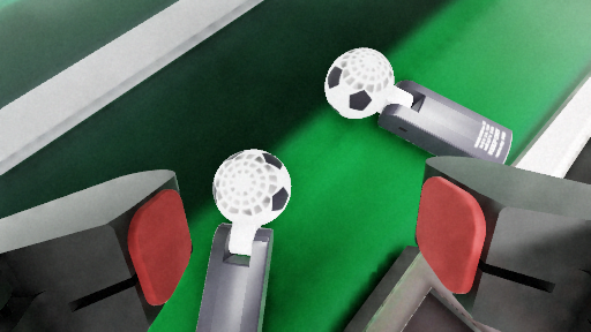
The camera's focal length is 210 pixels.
[request] Which of pixel (321, 81) and pixel (588, 243) is at the front, depth-wise?
[reply] Pixel (588, 243).
[request] Depth estimate for pixel (338, 270), please. In millimetres, please.
[reply] Around 185 mm.
[request] So how far away from us is pixel (152, 301) in this picture (millimetres)?
[reply] Around 62 mm.
[request] More than 400 mm between the camera and pixel (442, 303)? Yes or no?
[reply] No.
[request] How far into the scene is pixel (318, 40), counting from the camera (millimetres)?
[reply] Around 268 mm.
[request] What depth does the camera see pixel (382, 227) at (millimetres)?
[reply] Around 195 mm.
